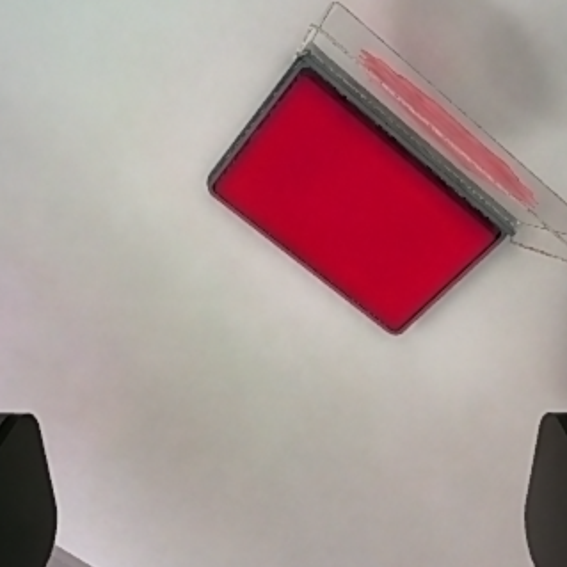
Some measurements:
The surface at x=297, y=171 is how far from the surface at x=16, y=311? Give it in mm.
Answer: About 184 mm
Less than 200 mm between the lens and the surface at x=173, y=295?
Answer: No
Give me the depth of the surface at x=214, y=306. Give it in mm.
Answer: About 349 mm
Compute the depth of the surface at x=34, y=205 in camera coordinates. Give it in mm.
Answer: About 340 mm
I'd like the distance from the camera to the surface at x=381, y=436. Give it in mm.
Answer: About 370 mm
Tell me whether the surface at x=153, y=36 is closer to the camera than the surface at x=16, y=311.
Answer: Yes
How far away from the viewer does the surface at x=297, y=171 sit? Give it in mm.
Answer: About 297 mm
